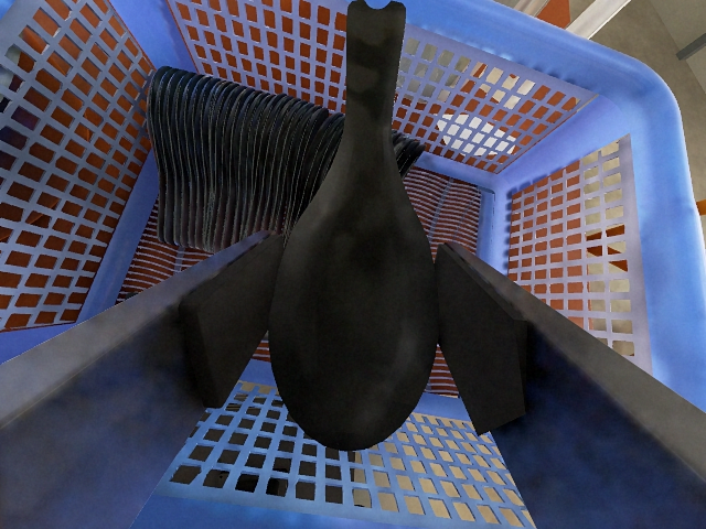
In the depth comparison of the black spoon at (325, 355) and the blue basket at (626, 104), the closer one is the black spoon.
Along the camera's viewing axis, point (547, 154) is 24 centimeters out.
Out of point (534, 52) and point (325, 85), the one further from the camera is point (325, 85).
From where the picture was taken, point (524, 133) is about 23 centimeters away.
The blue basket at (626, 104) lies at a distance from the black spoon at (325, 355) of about 30 centimeters.
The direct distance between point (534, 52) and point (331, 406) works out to 27 centimeters.
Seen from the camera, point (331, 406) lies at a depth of 6 centimeters.
